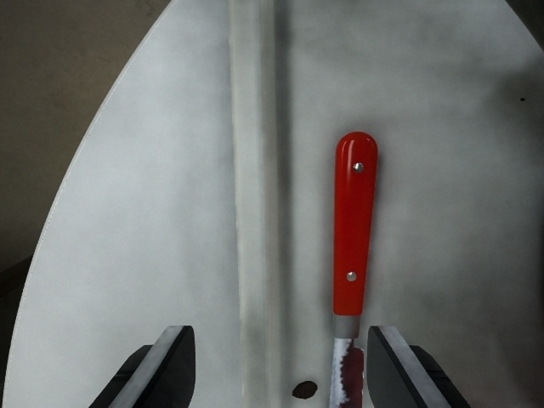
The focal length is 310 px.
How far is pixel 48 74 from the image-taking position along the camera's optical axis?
89.3cm

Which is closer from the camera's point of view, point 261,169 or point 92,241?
point 261,169

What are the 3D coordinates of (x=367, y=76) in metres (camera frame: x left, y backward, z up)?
(-0.044, -0.139, 0.059)

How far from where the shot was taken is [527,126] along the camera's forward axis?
0.137m

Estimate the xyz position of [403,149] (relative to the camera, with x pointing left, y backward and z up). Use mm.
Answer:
(-62, -142, 26)

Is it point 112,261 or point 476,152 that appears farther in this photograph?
point 112,261

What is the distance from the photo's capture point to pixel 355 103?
0.462 ft

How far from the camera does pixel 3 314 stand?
3.321 ft

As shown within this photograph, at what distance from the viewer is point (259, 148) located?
12.1cm

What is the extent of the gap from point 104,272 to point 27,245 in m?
1.043

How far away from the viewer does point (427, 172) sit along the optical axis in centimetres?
14.3

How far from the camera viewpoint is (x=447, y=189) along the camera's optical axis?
14.4 cm

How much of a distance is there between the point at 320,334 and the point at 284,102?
117 mm

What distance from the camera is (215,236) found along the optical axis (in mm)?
159

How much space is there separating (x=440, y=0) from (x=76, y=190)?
19.4 centimetres

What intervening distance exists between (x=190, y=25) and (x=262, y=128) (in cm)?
6.8

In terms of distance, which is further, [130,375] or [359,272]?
[359,272]
